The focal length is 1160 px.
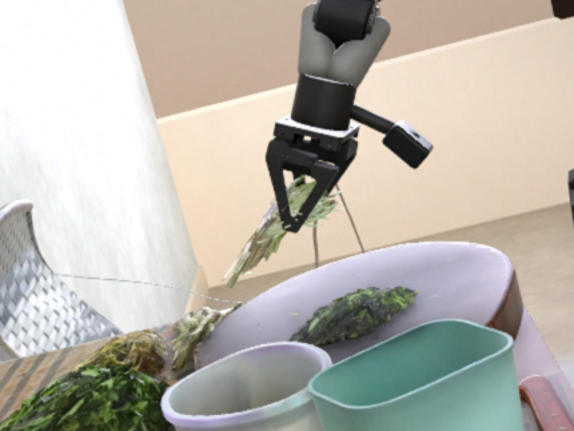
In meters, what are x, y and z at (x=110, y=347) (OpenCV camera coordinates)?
(-0.208, 0.155, 1.365)

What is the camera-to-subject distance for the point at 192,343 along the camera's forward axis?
135.8cm

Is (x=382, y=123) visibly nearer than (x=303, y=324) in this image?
Yes

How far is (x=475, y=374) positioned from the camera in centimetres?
89.2

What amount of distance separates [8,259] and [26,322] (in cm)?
10.8

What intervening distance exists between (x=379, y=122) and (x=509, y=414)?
0.315m

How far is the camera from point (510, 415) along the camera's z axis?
916 millimetres

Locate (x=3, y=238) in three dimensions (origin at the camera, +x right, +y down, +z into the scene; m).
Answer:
(-0.452, 0.036, 1.839)

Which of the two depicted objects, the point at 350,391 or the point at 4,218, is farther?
the point at 4,218

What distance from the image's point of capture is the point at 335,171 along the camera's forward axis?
3.499 ft

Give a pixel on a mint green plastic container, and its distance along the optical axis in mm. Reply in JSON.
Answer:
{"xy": [414, 418], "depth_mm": 872}

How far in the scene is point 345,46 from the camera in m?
1.096

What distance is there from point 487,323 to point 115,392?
0.381 meters

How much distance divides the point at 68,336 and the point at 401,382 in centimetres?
115.0

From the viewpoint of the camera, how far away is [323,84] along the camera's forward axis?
108.0 centimetres

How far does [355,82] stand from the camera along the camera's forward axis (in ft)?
3.575

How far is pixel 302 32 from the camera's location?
1.111 metres
